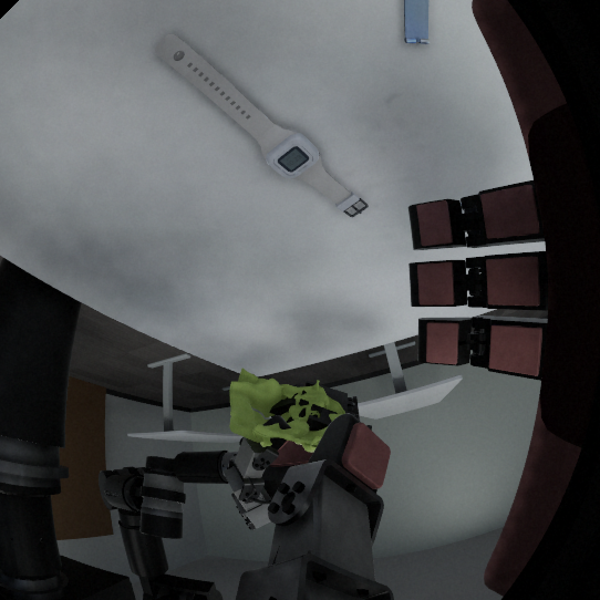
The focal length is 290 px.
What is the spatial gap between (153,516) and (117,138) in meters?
0.466

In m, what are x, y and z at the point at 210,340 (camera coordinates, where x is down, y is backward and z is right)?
(0.071, -0.500, -0.159)

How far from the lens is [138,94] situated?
14.1 centimetres

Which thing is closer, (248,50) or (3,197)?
(248,50)

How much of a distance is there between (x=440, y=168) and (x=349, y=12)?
166 mm

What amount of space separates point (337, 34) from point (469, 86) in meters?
0.112

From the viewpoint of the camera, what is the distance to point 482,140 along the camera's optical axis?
0.201 metres

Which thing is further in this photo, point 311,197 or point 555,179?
point 311,197

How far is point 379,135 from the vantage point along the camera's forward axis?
0.201 meters

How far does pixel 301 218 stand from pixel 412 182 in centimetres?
11.4

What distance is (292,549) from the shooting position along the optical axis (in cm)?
6.1

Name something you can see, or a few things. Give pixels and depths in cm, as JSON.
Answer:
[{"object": "white watch", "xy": [279, 155], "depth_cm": 19.9}, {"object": "blue watch", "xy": [420, 19], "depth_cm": 11.2}, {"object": "green cloth", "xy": [262, 392], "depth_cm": 32.6}]

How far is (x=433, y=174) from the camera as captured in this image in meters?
0.239

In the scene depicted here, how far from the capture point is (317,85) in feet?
0.529

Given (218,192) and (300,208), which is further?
(300,208)

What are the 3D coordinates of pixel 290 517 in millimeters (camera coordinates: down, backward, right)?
(64, -70, -3)

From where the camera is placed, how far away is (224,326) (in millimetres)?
457

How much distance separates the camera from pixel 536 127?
14 millimetres
